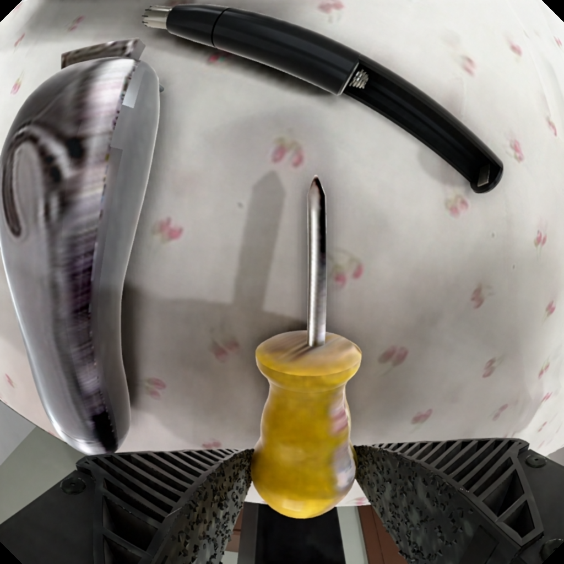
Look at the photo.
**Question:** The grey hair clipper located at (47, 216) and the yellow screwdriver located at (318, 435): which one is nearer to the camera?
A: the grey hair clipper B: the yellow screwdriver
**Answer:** A: the grey hair clipper

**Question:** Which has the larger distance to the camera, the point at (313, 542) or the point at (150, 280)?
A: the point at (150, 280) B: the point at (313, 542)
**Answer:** B: the point at (313, 542)

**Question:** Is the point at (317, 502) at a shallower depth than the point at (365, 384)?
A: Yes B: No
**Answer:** A: Yes

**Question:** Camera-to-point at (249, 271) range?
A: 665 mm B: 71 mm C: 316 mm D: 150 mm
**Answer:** B: 71 mm

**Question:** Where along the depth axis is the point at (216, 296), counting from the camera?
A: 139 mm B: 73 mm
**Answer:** B: 73 mm

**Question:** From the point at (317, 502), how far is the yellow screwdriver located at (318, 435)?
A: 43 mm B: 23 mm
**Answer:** B: 23 mm

